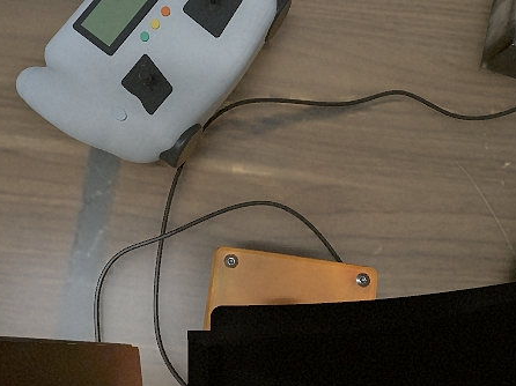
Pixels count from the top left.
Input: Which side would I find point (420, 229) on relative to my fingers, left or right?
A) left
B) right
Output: B)
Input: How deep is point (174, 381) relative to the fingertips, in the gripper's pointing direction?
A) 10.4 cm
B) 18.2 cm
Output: A)
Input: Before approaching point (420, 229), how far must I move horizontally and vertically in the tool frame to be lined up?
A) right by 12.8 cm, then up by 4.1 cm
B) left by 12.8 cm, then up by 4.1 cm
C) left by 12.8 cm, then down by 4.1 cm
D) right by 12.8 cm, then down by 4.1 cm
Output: D)
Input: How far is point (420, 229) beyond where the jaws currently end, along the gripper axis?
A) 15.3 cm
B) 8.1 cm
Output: A)
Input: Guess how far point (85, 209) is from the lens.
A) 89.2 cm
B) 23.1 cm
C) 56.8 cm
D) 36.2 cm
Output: B)
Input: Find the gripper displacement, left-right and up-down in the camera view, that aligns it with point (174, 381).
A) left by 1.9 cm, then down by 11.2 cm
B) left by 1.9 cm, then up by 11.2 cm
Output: A)
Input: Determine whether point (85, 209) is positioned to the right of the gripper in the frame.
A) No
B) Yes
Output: A)
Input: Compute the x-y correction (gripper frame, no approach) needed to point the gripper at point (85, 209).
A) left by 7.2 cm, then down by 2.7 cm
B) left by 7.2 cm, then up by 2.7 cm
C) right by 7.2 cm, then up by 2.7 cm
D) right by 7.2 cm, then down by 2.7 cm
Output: A)
